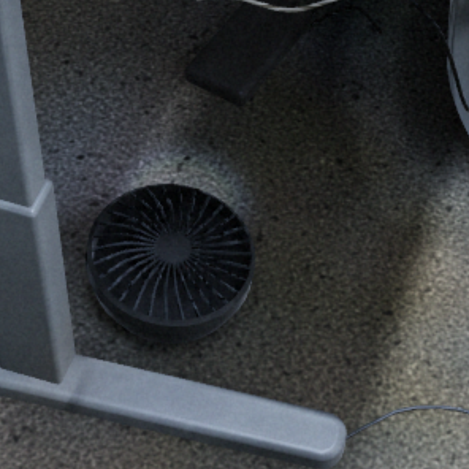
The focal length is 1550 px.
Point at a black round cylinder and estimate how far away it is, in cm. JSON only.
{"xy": [186, 255], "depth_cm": 191.2}
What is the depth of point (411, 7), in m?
2.33
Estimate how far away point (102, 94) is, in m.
2.17
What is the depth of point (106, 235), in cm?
190.8
